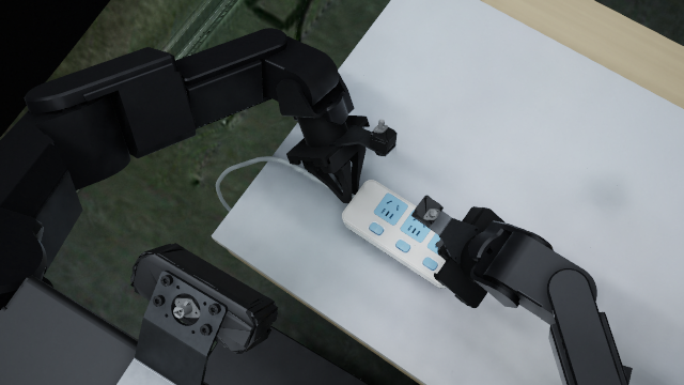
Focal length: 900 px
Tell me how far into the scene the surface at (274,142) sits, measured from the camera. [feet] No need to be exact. 7
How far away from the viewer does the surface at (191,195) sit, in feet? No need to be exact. 7
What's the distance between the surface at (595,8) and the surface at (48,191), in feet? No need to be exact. 3
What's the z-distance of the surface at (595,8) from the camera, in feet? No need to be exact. 4
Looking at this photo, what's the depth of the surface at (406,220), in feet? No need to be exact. 4
